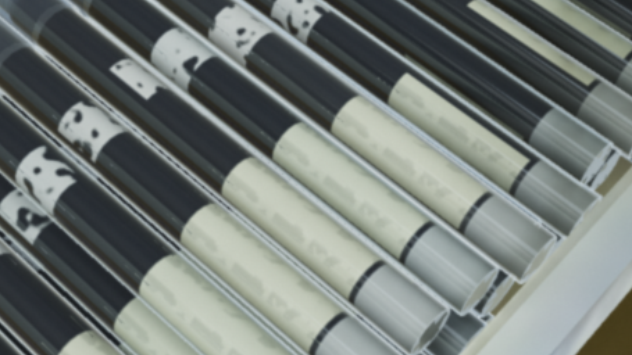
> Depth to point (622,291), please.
10.7cm
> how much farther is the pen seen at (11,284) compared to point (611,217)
6.7cm
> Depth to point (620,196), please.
10.7cm
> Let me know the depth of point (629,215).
10.6cm
